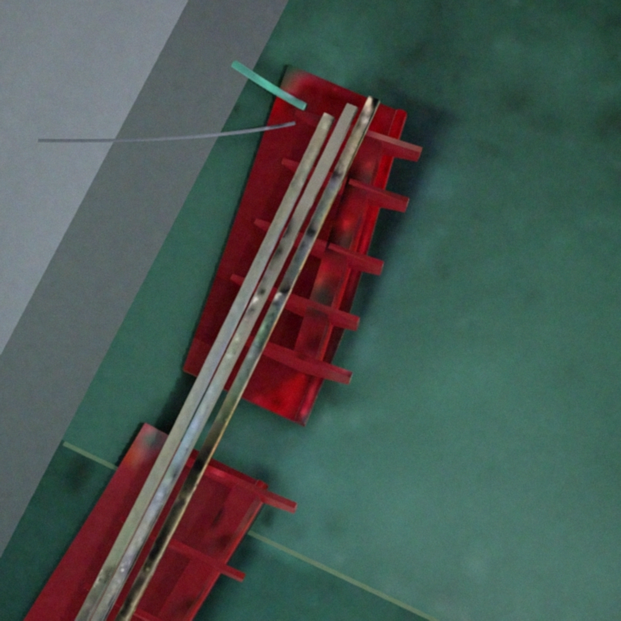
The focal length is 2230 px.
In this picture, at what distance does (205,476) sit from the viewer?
1165mm

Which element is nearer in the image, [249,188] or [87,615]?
[87,615]

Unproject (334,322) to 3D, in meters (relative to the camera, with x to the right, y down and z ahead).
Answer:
(0.013, 0.006, 1.174)

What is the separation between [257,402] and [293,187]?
0.379ft

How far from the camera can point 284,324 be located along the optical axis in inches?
46.82

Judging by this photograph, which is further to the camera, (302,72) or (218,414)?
(302,72)

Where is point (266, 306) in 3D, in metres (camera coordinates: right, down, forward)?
(-0.024, -0.002, 1.190)

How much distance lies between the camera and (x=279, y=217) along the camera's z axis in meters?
1.18

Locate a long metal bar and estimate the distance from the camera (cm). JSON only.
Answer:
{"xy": [242, 302], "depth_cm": 116.7}

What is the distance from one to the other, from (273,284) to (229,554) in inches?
5.61

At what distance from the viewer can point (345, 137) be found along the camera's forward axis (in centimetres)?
120.5

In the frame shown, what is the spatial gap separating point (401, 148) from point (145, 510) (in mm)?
234

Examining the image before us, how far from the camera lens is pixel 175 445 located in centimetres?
114.8

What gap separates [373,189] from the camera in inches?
46.31

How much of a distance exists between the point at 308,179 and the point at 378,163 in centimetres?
4.0

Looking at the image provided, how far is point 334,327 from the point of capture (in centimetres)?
118.9

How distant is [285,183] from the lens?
3.958 feet
